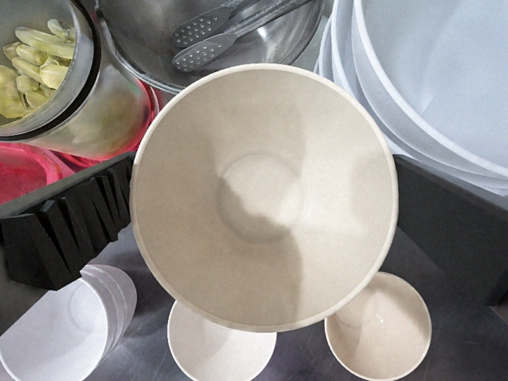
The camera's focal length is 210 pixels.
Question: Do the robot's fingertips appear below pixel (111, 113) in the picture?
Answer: yes

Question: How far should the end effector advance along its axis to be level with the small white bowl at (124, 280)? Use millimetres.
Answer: roughly 69 millimetres

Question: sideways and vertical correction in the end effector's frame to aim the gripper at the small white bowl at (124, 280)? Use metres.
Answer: 0.13 metres left; 0.14 metres down

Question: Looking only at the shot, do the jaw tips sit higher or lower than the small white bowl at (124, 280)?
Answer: higher

